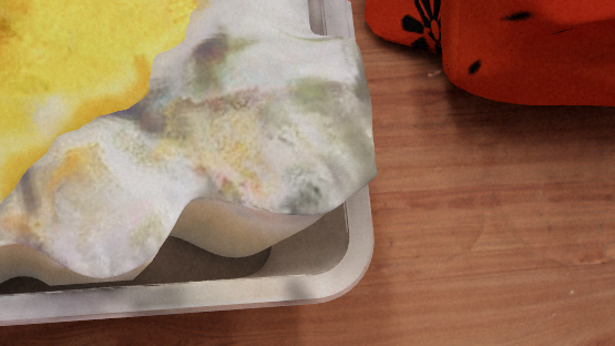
Give an estimate of the distance between the surface at (450, 164) and the surface at (83, 122). Answer: About 275 mm.
How much distance separates the camera from the surface at (83, 122)? Answer: About 898 mm.
Could you estimate how far the surface at (269, 233) is from the camera? Answer: About 945 mm.
How far from the camera would you say the surface at (444, 179) is? Answer: About 1075 mm.
How far is the surface at (438, 267) from me, looking through this camera? Answer: About 1058 mm.
How far away does the surface at (450, 164) sit from the point where this was shot? Answer: About 1078 mm.
